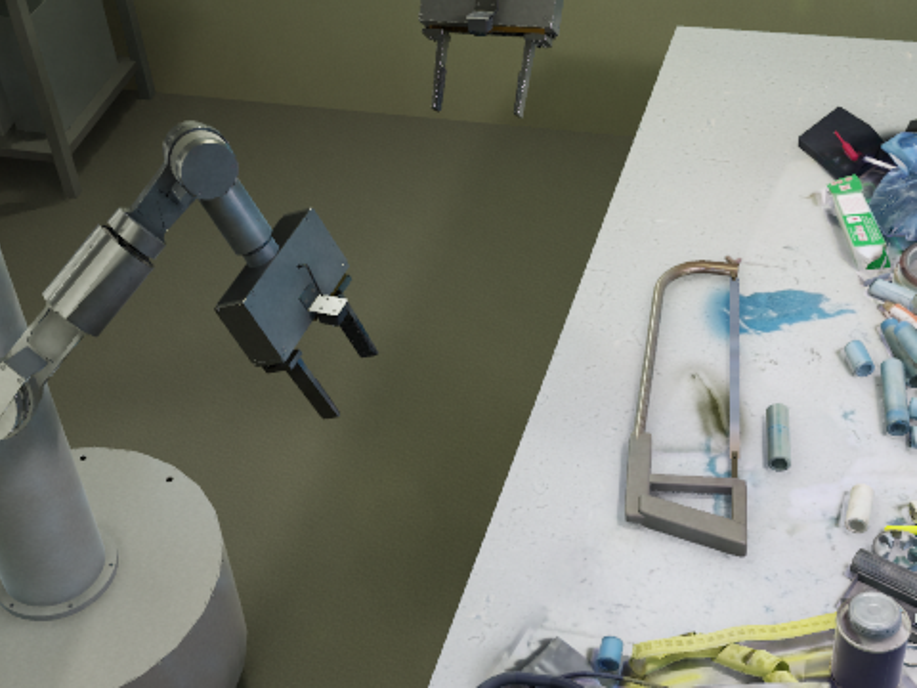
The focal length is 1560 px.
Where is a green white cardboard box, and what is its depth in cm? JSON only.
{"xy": [856, 211], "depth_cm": 190.0}
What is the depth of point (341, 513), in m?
2.705
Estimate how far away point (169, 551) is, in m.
2.337
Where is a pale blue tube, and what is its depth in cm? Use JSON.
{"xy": [895, 383], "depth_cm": 170.0}
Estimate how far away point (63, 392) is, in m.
3.041
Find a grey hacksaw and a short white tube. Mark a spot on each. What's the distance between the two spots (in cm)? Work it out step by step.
Grey hacksaw: at (707, 530), depth ≈ 158.6 cm
Short white tube: at (860, 505), depth ≈ 158.4 cm
Gap in the image plane ≈ 15.7 cm
Depth gap = 158.6 - 158.4 = 0.2 cm
Distance = sqrt(gap in the image plane^2 + depth gap^2) = sqrt(15.7^2 + 0.2^2) = 15.7 cm
